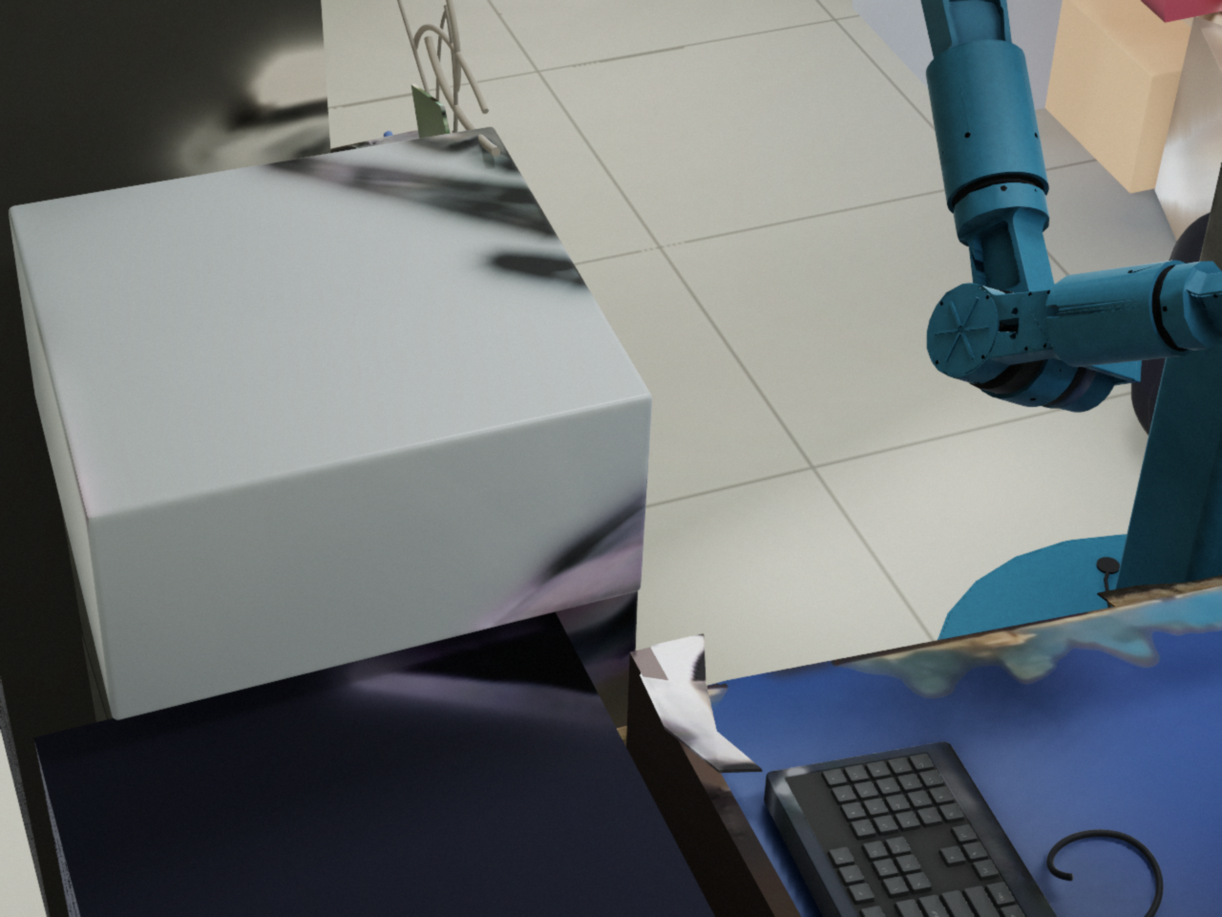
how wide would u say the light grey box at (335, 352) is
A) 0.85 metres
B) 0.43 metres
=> B) 0.43 metres
